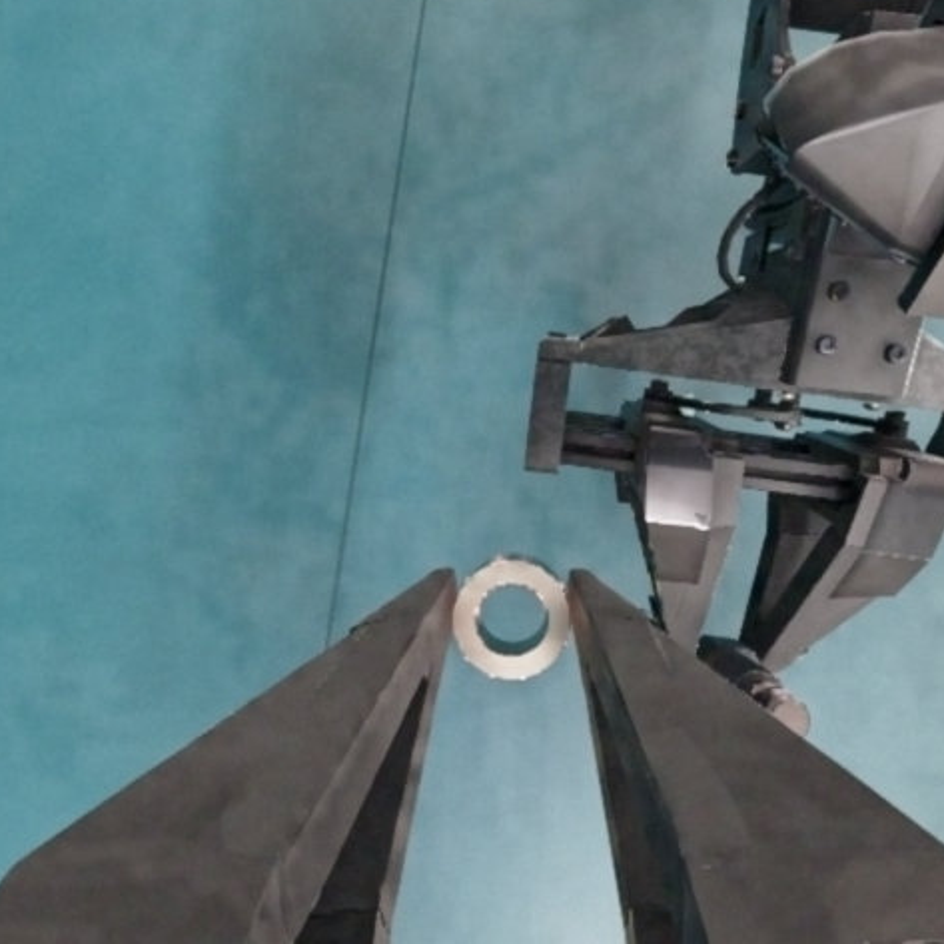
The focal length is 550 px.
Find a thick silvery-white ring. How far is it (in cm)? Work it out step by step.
Position in the image: (531, 651)
Opposite edges: (511, 552), (511, 678)
Span in pixels = 678 - 552 = 126 px
Real span ≈ 2.6 cm
Depth = focal length · real span / span in pixels = 550 · 2.6 / 126 = 11.3 cm
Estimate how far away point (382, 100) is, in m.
0.276
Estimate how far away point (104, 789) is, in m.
0.252
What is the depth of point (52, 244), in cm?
27.0
